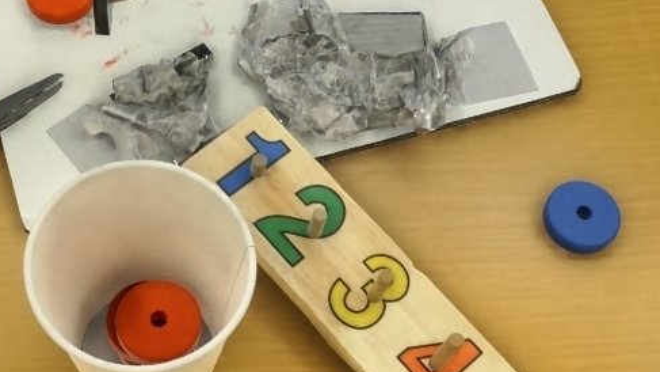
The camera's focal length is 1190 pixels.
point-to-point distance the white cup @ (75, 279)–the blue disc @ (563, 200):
24.5 cm
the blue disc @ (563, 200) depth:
60.1 cm
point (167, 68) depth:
59.3 cm
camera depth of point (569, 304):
58.6 cm
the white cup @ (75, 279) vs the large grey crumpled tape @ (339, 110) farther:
the large grey crumpled tape
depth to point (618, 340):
58.0 cm
